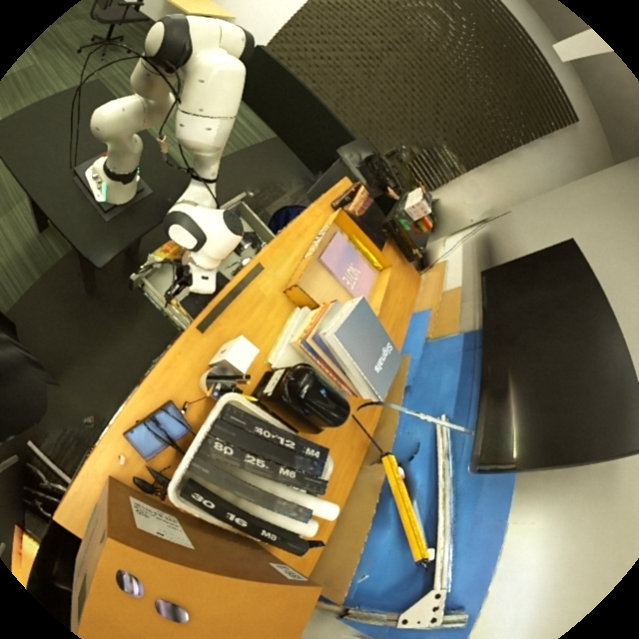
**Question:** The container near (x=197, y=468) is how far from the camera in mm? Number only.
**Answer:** 431

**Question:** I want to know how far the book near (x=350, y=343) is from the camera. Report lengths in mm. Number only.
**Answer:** 662

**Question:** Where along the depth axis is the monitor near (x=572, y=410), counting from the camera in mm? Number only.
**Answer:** 417

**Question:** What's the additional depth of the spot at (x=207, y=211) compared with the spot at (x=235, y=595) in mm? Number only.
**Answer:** 278

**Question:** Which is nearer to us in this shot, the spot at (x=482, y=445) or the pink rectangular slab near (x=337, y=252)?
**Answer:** spot at (x=482, y=445)

